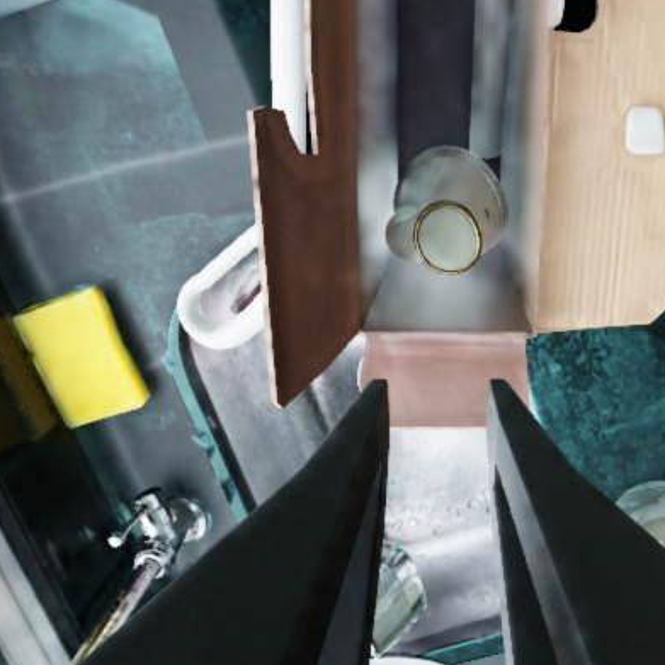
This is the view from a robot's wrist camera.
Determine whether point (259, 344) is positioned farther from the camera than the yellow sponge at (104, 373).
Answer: yes
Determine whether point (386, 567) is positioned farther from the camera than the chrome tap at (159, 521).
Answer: no
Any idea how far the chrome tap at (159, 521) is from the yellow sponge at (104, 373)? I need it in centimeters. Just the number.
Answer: 13.9
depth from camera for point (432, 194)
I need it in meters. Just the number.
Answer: 0.288
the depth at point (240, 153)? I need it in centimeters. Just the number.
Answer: 47.5
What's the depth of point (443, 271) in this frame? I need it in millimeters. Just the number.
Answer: 276
